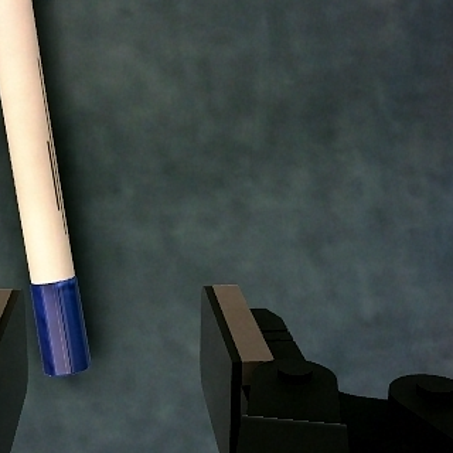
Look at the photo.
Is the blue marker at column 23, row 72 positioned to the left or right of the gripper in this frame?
left
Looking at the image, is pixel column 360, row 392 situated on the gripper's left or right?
right
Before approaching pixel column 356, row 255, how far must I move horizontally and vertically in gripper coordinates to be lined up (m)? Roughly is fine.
0.08 m right, 0.02 m down
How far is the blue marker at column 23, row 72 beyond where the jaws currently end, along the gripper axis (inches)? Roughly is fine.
4 in
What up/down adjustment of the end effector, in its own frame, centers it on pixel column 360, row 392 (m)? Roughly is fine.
0.07 m down
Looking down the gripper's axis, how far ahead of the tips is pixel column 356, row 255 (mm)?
111 mm
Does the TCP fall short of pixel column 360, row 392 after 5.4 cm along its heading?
yep
